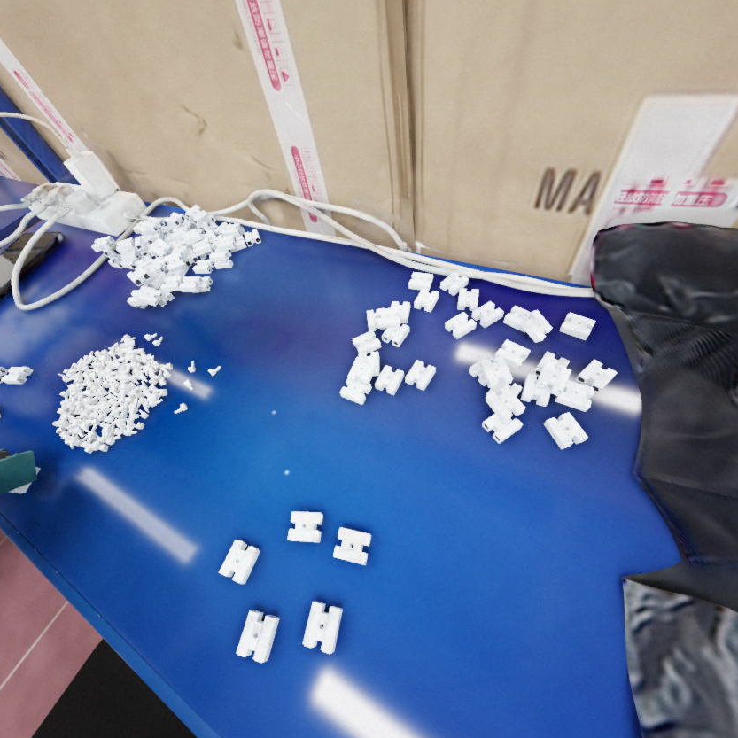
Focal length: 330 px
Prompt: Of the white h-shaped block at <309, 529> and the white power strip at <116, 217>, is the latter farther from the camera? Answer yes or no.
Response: Yes.

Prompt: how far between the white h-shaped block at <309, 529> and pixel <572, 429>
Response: 7.4 inches.

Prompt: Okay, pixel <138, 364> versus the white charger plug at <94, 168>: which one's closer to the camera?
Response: Pixel <138, 364>.

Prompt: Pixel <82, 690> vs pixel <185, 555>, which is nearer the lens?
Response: Pixel <185, 555>.

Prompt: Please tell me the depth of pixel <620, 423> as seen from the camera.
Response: 9.2 inches.

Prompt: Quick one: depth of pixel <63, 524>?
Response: 9.6 inches.

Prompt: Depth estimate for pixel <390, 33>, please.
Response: 9.3 inches.

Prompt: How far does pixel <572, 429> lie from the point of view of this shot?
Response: 8.9 inches.

